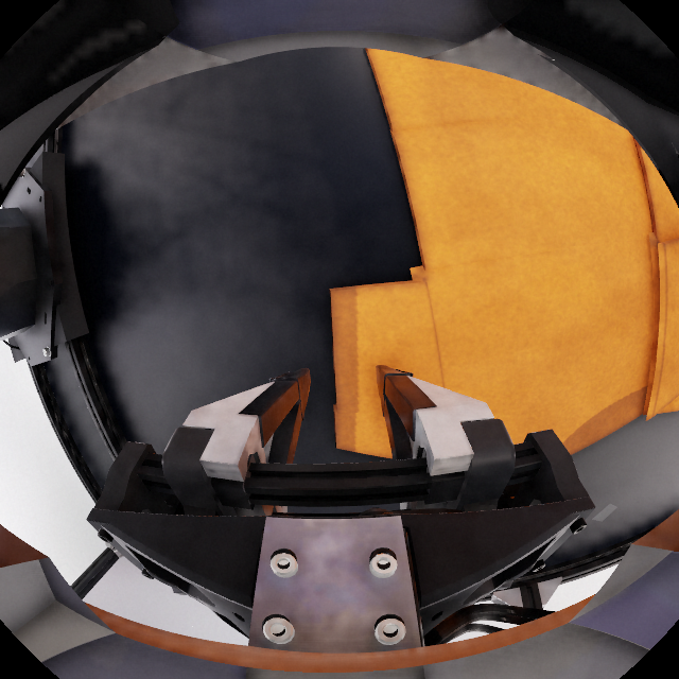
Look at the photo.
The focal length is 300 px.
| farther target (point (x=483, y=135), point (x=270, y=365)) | Point (x=270, y=365). |
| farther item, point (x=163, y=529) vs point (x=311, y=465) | Point (x=311, y=465). |
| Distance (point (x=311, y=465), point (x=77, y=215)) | 31.0cm. |
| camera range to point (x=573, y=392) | 14.9cm. |
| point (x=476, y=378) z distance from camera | 16.1cm. |
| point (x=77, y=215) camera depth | 19.7cm. |
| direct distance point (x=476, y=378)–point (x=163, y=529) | 16.3cm. |
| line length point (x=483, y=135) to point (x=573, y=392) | 16.0cm. |
